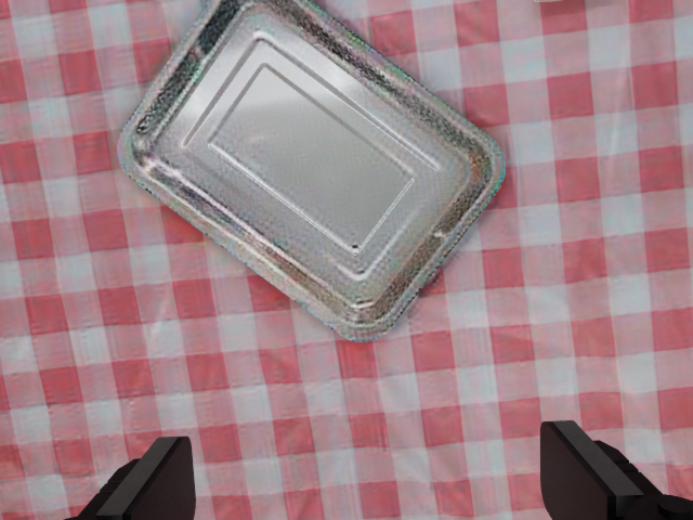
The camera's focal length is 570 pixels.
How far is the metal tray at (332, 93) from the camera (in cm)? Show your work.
Actual span ≈ 25.3 cm
Edges: (173, 53), (444, 257)
Span in pixels = √((444 − 173)² + (257 − 53)²) = 339 px
Depth = focal length × actual span ÷ span in pixels = 570 × 25.3 ÷ 339 = 42.5 cm
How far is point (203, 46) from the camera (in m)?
0.430
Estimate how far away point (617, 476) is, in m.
0.109
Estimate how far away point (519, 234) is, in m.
0.443
